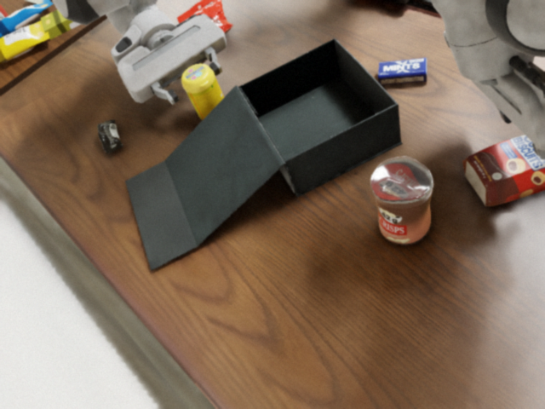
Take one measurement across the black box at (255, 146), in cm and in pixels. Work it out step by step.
True size ≈ 44.0 cm
Opposite edges: (132, 208), (380, 84)
Apparent size = sqrt((380 - 132)^2 + (208 - 84)^2) = 277 px
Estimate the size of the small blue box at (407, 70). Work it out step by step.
True size ≈ 7.7 cm
Opposite edges: (378, 73), (426, 69)
Apparent size = sqrt((426 - 378)^2 + (73 - 69)^2) = 48 px
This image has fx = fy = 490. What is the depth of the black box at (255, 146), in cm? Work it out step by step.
Distance from the camera = focal length * true size / apparent size = 490 * 44.0 / 277 = 77.8 cm
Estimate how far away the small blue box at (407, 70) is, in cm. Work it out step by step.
Distance from the camera = focal length * true size / apparent size = 490 * 7.7 / 48 = 78.6 cm
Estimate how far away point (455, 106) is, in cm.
75.8
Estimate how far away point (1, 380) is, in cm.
34.5
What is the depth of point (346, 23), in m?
0.95
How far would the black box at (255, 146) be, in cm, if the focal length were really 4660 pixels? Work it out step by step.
Distance from the camera = focal length * true size / apparent size = 4660 * 44.0 / 277 = 740.2 cm
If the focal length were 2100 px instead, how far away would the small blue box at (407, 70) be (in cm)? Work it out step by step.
Distance from the camera = focal length * true size / apparent size = 2100 * 7.7 / 48 = 336.9 cm
